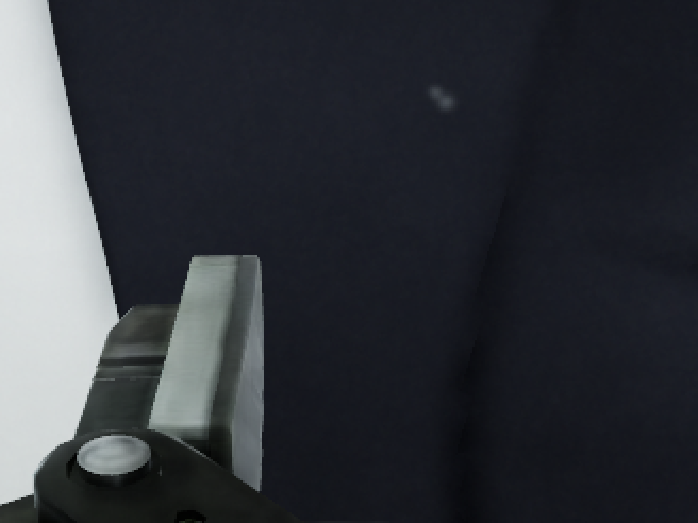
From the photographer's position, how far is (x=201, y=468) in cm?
11.2

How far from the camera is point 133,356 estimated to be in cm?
13.9

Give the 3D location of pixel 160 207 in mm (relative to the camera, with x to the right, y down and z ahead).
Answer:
(-40, -11, 326)

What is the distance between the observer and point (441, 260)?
31.3 centimetres

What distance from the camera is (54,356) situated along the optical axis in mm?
331

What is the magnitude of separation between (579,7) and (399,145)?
0.048 metres

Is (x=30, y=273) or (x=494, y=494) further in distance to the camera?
(x=30, y=273)

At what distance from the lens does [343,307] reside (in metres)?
0.313

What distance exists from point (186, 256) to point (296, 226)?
0.024 m

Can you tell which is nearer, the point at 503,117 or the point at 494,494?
the point at 494,494

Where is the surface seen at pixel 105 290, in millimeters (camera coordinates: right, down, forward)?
(-53, 6, 333)

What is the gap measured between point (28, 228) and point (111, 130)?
0.029 m

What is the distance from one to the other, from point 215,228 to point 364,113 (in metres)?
0.040

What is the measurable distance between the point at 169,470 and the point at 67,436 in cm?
22.3

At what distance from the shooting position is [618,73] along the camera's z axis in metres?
0.316

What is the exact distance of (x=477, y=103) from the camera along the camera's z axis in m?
0.327

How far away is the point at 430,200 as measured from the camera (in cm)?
31.9

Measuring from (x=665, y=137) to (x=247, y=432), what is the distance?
7.63 inches

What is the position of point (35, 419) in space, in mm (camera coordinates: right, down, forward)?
(-67, 34, 329)

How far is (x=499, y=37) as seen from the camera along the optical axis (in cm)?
32.8
